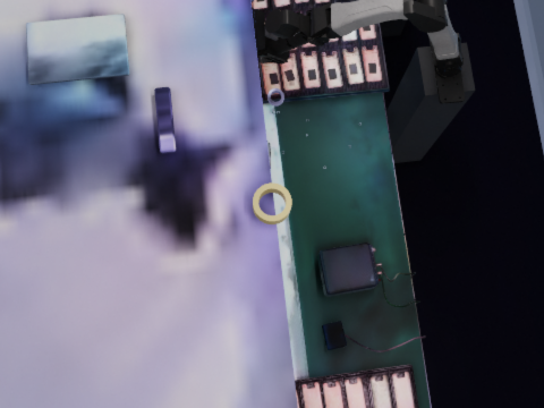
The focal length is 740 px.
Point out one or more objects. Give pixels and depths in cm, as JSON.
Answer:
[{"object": "flat rectangular panel", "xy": [49, 54], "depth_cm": 148.6}, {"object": "yellow tape roll", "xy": [265, 188], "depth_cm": 140.7}, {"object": "black work tray", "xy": [376, 86], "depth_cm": 197.9}, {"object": "dark purple bar", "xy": [166, 116], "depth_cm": 145.7}, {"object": "dark rectangular box", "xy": [355, 258], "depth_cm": 180.8}]

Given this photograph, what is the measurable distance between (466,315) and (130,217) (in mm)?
1560

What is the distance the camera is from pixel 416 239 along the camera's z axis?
2.655 m

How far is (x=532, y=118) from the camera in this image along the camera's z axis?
108.28 inches

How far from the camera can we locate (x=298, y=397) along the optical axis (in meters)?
1.813

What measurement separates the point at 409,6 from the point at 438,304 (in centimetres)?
132.8

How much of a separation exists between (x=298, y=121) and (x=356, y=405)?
0.745 metres

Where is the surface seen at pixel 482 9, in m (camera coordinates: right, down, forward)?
(0.819, -0.757, 2.839)

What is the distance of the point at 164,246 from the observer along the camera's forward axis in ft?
4.664

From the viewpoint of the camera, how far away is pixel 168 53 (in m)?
1.500

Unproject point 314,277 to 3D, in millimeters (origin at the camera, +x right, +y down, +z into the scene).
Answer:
(109, 187, 1883)

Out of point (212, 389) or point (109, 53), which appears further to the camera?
point (109, 53)

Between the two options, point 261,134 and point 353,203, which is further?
point 353,203

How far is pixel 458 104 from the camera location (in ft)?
6.891

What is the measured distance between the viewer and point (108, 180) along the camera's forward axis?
1447 millimetres

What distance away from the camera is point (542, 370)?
2.563 meters

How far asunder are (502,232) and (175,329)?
163.8 centimetres

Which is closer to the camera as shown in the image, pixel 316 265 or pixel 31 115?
pixel 31 115
